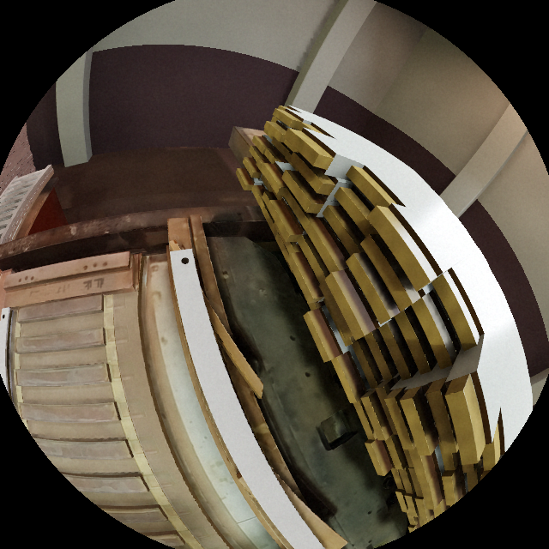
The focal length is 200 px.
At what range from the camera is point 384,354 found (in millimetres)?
67

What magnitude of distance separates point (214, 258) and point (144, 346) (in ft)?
0.510

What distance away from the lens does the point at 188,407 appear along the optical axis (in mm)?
195

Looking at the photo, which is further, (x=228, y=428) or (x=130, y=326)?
(x=130, y=326)

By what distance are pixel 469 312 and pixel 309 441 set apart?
227mm

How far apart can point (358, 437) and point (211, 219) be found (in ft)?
1.262

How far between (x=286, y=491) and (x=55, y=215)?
3.819ft

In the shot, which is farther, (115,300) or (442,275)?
(115,300)

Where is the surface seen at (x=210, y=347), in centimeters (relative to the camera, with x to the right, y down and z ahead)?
(-5.0, 5.8, 14.6)

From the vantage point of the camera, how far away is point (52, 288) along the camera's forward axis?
15.8 centimetres

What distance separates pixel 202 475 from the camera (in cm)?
14.6

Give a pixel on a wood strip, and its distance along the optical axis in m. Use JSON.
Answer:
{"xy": [244, 371], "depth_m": 0.161}

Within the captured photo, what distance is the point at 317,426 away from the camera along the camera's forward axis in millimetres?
188

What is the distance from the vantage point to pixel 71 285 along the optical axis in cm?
17.7

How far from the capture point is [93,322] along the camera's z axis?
0.181m

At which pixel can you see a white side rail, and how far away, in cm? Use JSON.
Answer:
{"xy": [193, 325], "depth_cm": 15.1}

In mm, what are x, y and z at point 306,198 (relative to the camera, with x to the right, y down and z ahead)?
(12, -29, 72)

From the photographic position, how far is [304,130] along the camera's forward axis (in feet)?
0.216
